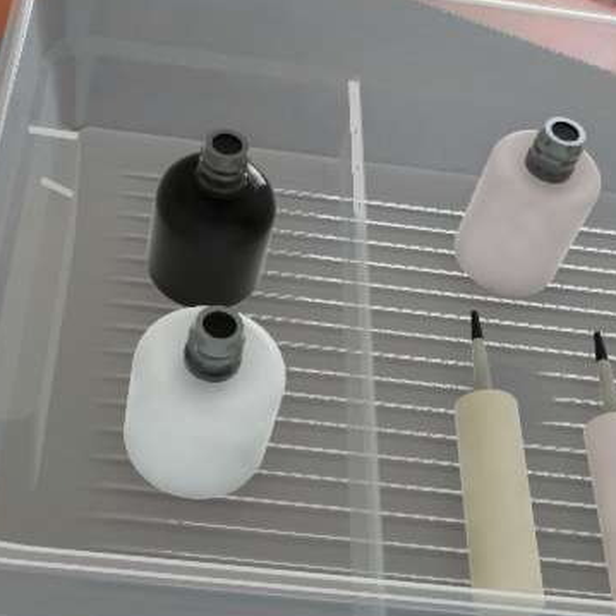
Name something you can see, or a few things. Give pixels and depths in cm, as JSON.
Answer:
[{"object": "white bottle", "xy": [191, 383], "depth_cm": 26.3}, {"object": "cream brush cap", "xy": [483, 441], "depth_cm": 29.3}, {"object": "pale pink bottle", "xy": [513, 215], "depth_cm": 32.1}, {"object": "black bottle", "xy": [222, 206], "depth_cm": 29.7}]

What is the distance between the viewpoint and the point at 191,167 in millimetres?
304

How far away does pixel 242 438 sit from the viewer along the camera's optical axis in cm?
26.6

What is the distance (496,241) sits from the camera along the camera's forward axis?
0.33m

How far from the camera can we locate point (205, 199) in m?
0.30

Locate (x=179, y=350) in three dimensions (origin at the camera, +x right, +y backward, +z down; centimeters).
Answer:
(-2.9, -26.8, 1.0)

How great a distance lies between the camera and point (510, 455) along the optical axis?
0.953 ft

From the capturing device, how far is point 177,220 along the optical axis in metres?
0.30

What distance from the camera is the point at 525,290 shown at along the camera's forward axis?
0.34m

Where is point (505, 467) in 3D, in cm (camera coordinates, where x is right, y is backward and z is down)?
(4.7, -28.8, 3.8)

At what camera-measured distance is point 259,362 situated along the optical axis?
10.65 inches
